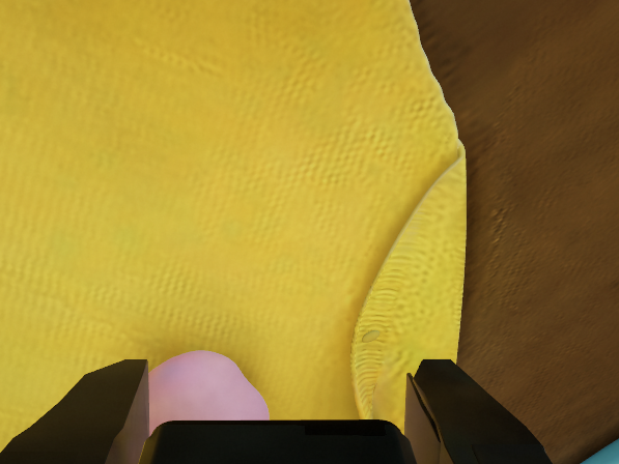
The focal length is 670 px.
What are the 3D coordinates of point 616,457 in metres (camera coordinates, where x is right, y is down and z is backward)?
(0.099, 0.073, -0.219)

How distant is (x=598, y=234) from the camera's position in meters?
0.20

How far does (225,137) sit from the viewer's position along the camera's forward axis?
0.601 ft

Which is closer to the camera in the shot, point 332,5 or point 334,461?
point 334,461

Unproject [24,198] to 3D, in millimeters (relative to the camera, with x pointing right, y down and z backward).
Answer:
(-80, -10, -184)

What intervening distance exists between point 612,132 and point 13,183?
0.17 m

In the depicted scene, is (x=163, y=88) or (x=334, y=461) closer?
(x=334, y=461)

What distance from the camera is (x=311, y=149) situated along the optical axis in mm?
186

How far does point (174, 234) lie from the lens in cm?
19.1

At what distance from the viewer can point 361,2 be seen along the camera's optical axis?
0.561 feet

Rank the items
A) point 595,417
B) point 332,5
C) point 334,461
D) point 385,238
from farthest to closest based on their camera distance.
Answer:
point 595,417
point 385,238
point 332,5
point 334,461

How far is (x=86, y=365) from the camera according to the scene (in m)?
0.20

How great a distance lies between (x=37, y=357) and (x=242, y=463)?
158 millimetres

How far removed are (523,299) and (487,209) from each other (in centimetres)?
3.2

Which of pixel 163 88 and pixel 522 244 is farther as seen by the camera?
pixel 522 244

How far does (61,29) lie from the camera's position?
17.1 centimetres

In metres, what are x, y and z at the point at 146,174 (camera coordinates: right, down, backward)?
(-0.046, -0.016, -0.185)

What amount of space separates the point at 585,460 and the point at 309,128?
146 millimetres

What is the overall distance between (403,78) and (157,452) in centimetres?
13.9

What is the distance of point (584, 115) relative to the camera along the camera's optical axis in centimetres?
19.1

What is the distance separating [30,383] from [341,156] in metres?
0.12

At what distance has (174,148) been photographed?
7.21 inches

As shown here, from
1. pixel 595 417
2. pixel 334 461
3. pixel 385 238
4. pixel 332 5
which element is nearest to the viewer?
pixel 334 461
